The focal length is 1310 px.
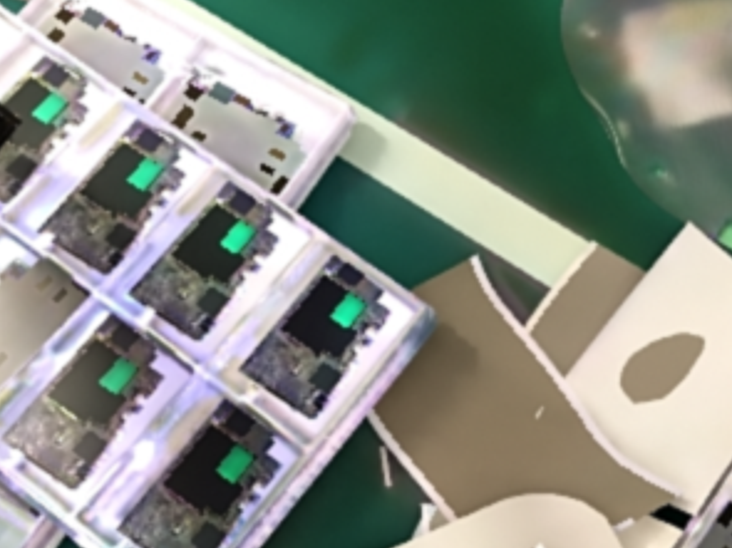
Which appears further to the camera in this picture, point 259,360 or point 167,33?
point 167,33

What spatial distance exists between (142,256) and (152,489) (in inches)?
5.54

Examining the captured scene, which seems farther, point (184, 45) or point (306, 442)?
point (184, 45)

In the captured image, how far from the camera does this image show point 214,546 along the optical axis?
71.4 centimetres

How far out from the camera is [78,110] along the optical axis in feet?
2.708

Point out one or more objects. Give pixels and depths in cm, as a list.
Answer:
- brown sheet [576, 308]: 80.2 cm
- white tray [316, 120]: 83.9 cm

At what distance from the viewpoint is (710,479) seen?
2.410ft

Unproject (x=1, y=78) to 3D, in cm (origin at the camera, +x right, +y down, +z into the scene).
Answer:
(-22.9, -12.3, 83.7)

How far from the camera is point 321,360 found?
758 mm

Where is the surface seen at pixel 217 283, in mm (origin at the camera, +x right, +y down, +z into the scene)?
(-87, 6, 778)

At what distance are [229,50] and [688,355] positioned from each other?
0.351 metres

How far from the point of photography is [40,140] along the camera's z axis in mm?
816

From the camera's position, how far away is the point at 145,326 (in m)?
0.763

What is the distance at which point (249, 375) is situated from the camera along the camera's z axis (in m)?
0.755

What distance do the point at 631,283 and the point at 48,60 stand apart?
15.44 inches

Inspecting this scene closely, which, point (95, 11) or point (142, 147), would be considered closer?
point (142, 147)

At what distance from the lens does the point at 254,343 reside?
76.4 centimetres

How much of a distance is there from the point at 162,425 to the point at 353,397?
0.353 ft
